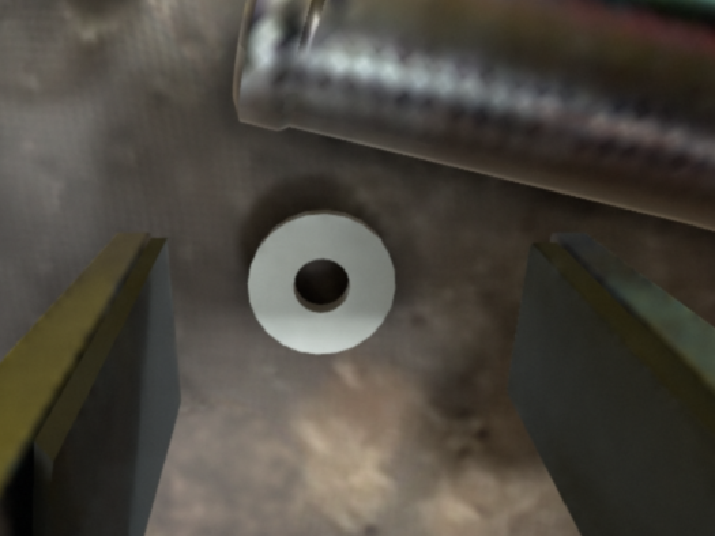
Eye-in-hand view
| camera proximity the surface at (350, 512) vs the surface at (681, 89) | The surface at (681, 89) |
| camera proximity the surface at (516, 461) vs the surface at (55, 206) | The surface at (55, 206) |
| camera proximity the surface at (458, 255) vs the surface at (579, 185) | The surface at (579, 185) |
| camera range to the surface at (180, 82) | 10.7 centimeters |
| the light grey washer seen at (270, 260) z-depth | 11.2 centimeters |
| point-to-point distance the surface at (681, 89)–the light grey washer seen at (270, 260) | 6.6 centimeters |
